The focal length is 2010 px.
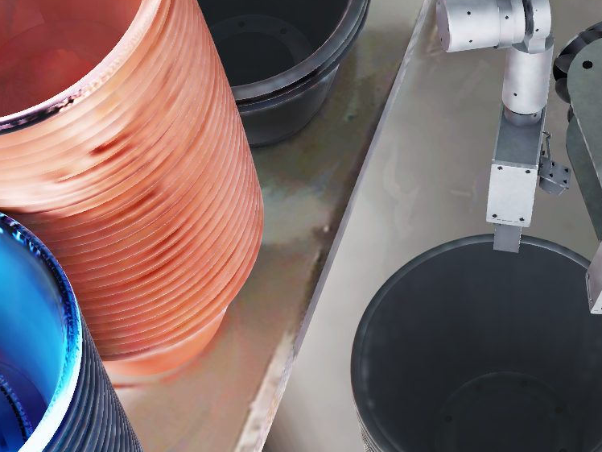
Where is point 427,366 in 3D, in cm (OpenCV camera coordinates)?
(13.9, 15.5, 221.7)

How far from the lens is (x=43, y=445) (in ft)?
5.201

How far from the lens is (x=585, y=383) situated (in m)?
2.192

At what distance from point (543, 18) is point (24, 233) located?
53.1 cm

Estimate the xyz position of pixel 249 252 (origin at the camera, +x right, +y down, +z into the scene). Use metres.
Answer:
(-0.050, 0.026, 1.975)

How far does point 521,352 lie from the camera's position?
7.357 feet

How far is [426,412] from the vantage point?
223.3cm

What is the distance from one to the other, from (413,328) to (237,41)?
0.397m

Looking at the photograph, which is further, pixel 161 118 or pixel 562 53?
pixel 562 53

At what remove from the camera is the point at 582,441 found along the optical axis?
7.219 ft

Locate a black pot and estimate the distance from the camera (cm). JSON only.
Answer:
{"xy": [290, 115], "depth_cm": 217.9}

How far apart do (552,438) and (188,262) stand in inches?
21.44

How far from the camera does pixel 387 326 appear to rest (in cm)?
213.4

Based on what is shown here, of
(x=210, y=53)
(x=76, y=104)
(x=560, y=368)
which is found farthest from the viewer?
(x=560, y=368)

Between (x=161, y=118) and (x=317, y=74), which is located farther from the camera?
(x=317, y=74)

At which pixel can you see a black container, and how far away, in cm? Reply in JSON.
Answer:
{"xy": [526, 391], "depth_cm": 224.2}

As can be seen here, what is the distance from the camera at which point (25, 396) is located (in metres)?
1.808

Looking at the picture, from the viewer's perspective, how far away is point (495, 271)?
216.2 cm

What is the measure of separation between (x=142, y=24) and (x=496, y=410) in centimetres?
78.8
